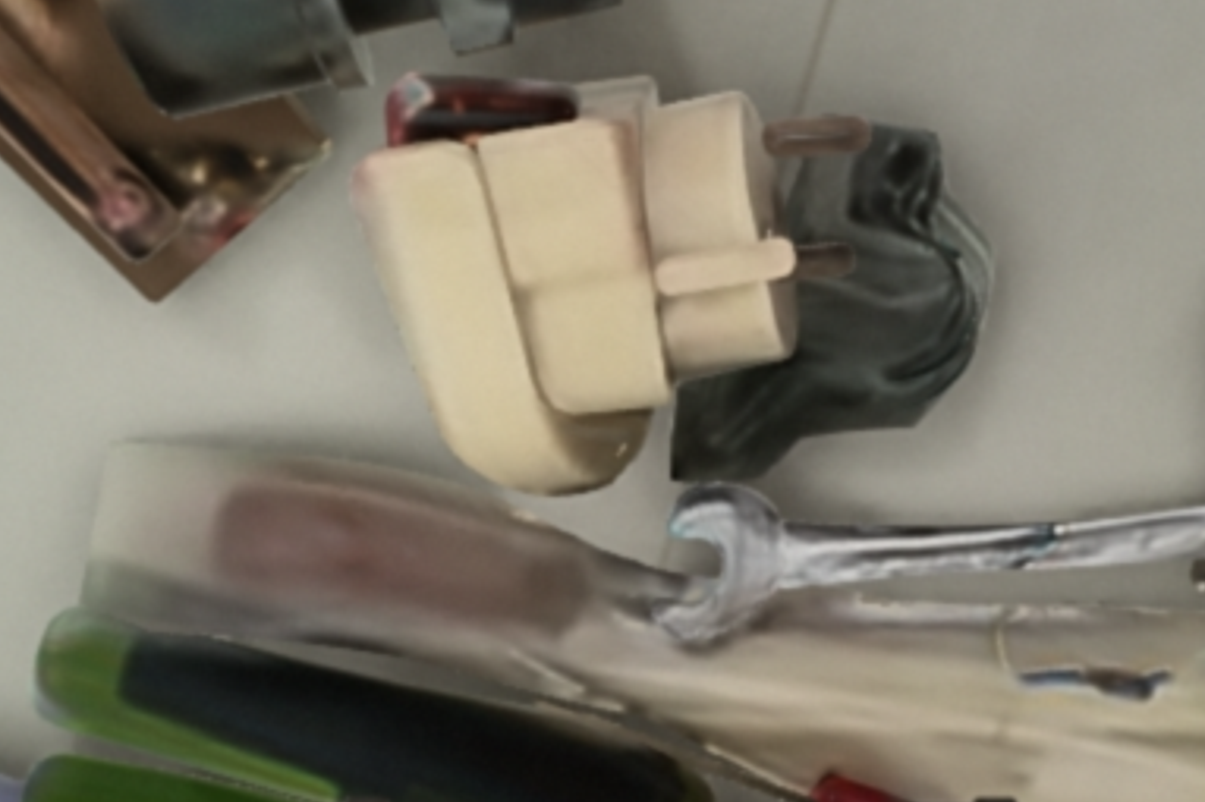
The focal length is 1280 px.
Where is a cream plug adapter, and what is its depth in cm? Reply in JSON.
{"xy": [633, 206], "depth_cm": 15.6}
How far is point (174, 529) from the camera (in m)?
0.204
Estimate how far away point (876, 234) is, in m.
0.182
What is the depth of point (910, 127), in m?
0.187
